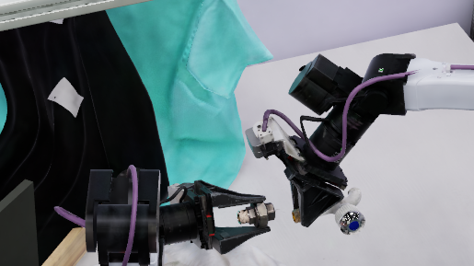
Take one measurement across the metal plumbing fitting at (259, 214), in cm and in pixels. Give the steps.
Real size ≈ 5.5 cm
Endpoints: (237, 219), (275, 212)
Apparent size = √((275 - 237)² + (219 - 212)²) = 39 px
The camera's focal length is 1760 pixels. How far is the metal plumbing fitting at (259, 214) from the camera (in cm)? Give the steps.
Depth = focal length × real size / apparent size = 1760 × 5.5 / 39 = 248.2 cm
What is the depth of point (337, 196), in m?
2.505
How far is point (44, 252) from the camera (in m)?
2.762
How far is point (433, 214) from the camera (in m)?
2.838
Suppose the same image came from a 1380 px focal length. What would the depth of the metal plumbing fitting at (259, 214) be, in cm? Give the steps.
Depth = focal length × real size / apparent size = 1380 × 5.5 / 39 = 194.6 cm
